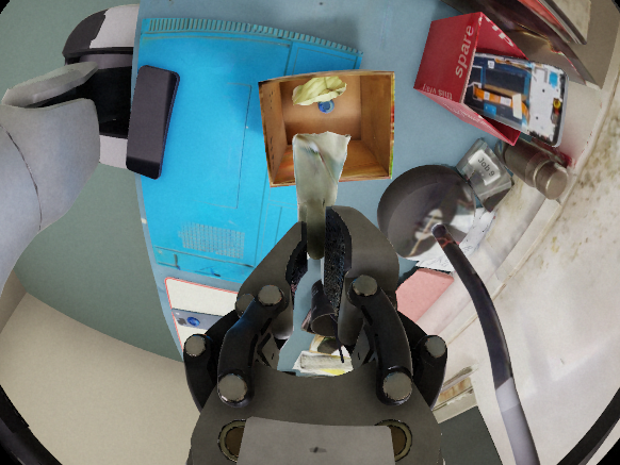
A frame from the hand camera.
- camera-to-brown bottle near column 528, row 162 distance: 26 cm
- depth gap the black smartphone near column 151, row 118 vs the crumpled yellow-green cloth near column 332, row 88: 4 cm
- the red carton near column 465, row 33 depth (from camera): 17 cm
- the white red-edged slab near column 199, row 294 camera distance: 54 cm
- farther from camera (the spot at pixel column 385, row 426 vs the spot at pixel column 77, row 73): The spot at pixel column 77, row 73
